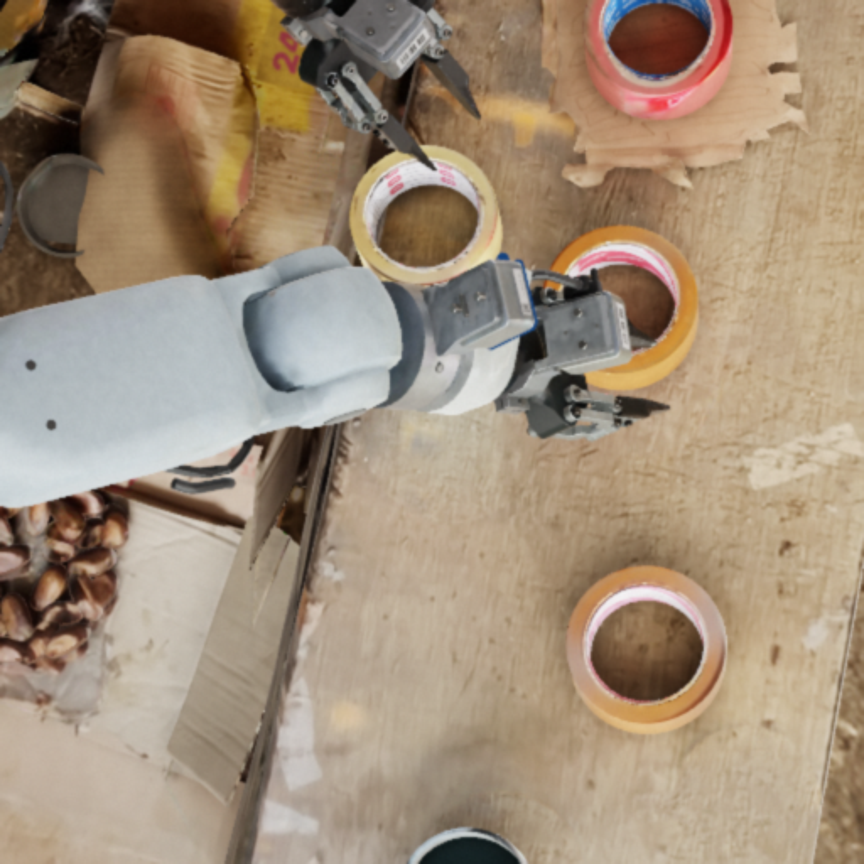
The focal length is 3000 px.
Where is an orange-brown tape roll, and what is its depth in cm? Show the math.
Position in the image: (684, 712)
Endpoints: (646, 565), (646, 734)
Span in the image = 734 - 565 = 169 px
Actual span ≈ 11.0 cm
Depth = focal length · actual span / span in the image = 3000 · 11.0 / 169 = 195.3 cm
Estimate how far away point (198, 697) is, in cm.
224.1
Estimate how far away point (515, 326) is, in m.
1.713
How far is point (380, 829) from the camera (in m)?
1.971
